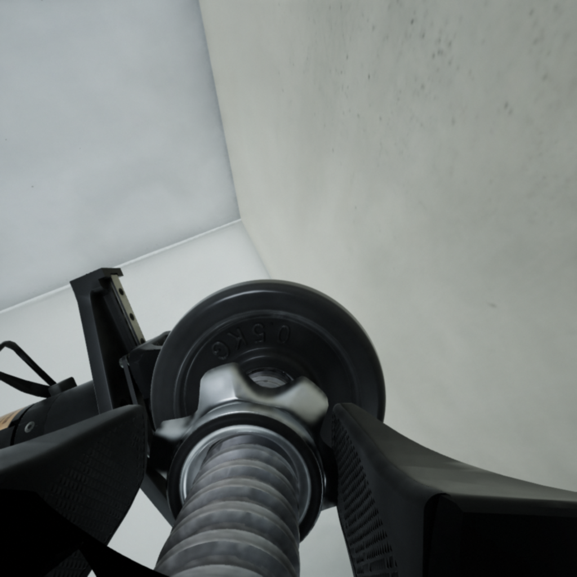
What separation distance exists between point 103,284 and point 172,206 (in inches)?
23.21

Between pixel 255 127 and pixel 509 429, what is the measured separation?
0.42m

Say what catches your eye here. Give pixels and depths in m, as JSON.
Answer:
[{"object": "silver collar nut", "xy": [288, 408], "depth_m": 0.085}]

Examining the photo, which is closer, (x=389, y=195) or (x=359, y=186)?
(x=389, y=195)

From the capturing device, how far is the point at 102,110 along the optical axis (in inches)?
19.90

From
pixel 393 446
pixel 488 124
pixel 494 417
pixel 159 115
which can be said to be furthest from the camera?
pixel 159 115

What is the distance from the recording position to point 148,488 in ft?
0.56

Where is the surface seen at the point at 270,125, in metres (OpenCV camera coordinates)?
(-0.021, -0.187, 0.393)

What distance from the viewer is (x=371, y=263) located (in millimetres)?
303

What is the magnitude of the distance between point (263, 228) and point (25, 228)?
1.396 feet

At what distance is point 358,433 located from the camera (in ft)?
0.24

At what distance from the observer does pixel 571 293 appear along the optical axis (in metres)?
0.14

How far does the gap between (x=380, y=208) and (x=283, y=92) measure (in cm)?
16.2

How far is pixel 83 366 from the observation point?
711mm

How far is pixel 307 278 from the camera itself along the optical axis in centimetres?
51.8

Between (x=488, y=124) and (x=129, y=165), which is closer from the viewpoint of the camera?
(x=488, y=124)

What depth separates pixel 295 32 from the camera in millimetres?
260

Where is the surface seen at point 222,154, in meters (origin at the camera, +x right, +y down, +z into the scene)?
(-0.129, -0.263, 0.672)
